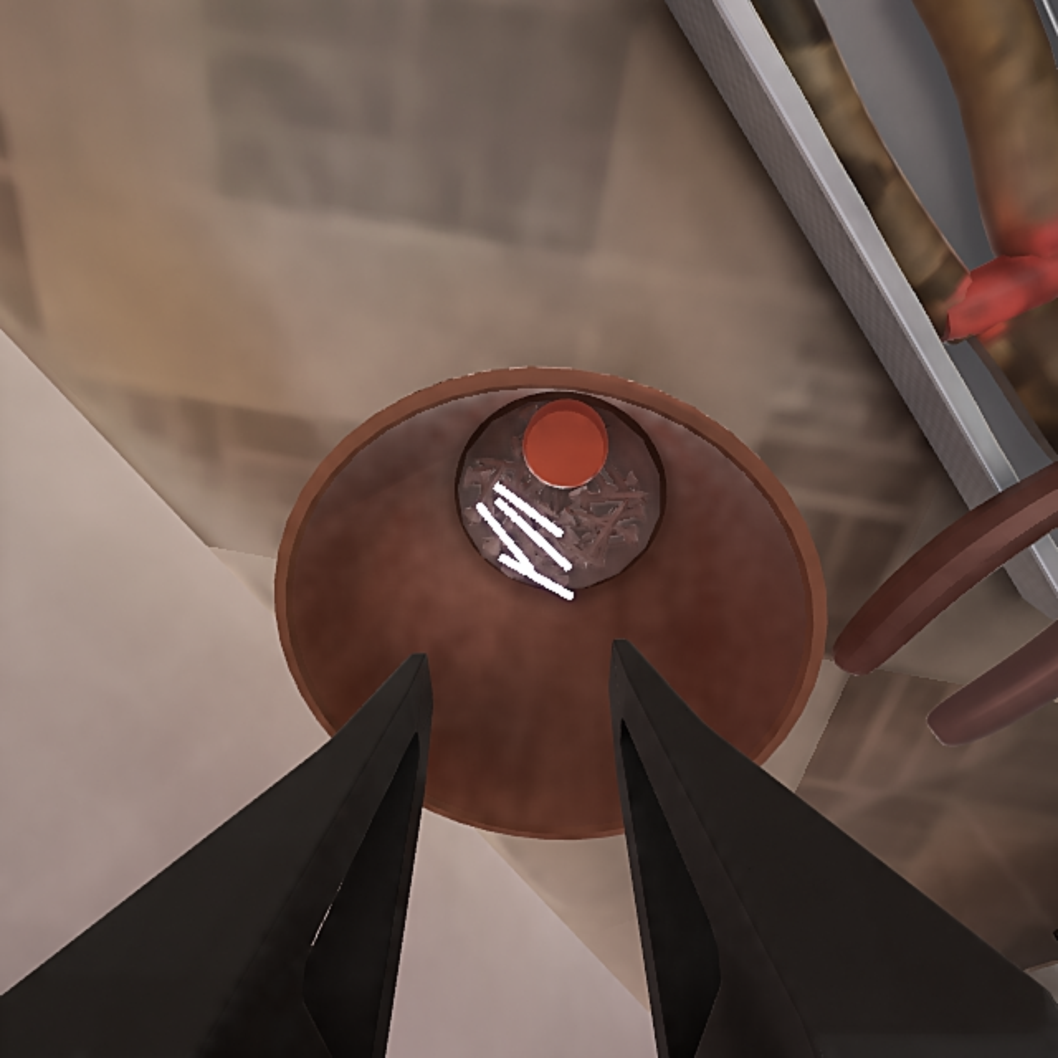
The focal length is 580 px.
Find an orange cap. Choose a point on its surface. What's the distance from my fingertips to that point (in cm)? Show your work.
Where the fingertips would meet: at (519, 668), depth ≈ 11.7 cm
Orange cap: at (551, 445), depth ≈ 19.0 cm
Forward = object depth - fingertip depth = 19.0 - 11.7 = 7.3 cm
Right of the fingertips ≈ 0.9 cm
Down from the fingertips ≈ -5.6 cm
Total distance = √(forward² + right² + down²) = √(7.3² + 0.9² + (-5.6)²) = 9.2 cm
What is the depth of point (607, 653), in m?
0.204
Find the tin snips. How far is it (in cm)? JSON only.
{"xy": [953, 552], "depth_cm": 17.1}
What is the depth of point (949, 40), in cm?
15.0
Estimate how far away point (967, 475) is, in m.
0.191
